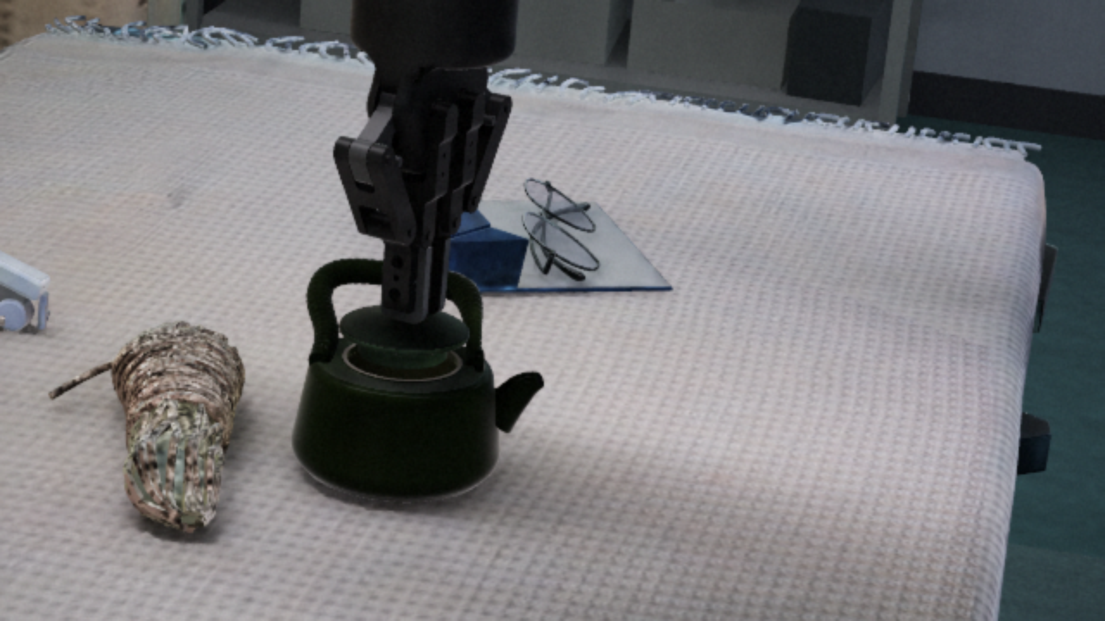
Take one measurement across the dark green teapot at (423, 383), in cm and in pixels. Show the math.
Actual size ~ 10.9 cm
Edge pixels: (305, 372), (535, 395)
Size in the image = sqrt((535 - 305)**2 + (395 - 372)**2) = 231 px
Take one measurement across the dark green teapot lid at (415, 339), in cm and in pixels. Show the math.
Actual size ~ 5.7 cm
Edge pixels: (341, 333), (464, 343)
Size in the image = sqrt((464 - 341)**2 + (343 - 333)**2) = 123 px
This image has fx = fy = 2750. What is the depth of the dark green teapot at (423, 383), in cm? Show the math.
Depth = focal length * actual size / size in the image = 2750 * 10.9 / 231 = 129.8 cm
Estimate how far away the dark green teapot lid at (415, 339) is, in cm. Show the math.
Depth = focal length * actual size / size in the image = 2750 * 5.7 / 123 = 127.4 cm
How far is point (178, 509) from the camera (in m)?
1.210
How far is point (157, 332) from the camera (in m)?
1.333
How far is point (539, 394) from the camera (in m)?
1.421
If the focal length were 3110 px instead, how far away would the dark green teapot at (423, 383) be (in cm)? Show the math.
Depth = focal length * actual size / size in the image = 3110 * 10.9 / 231 = 146.7 cm
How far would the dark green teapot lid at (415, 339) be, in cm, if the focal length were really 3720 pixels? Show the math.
Depth = focal length * actual size / size in the image = 3720 * 5.7 / 123 = 172.4 cm
